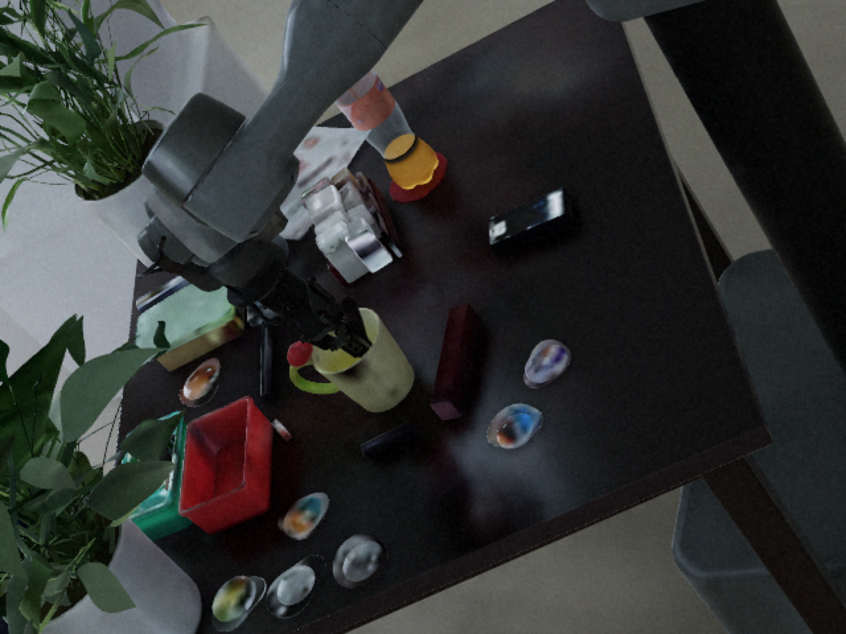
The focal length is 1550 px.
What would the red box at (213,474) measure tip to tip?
about 0.16 m

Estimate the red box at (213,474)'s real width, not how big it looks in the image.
about 0.11 m

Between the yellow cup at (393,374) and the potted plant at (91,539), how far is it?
about 0.39 m

